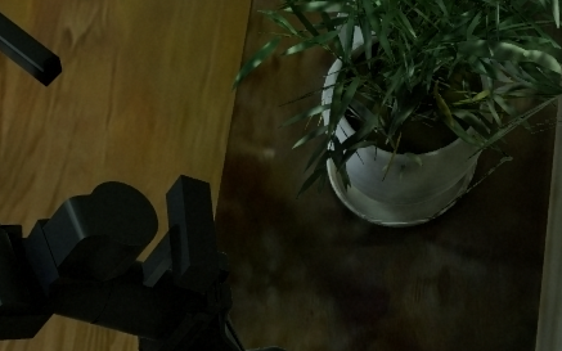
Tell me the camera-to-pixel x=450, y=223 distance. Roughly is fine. 2.2 m
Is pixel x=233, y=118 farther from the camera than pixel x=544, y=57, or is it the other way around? Pixel x=233, y=118
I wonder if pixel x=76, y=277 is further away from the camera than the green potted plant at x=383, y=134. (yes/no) No
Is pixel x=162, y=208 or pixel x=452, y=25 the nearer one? Pixel x=452, y=25
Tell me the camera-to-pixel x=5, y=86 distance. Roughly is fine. 3.2 m
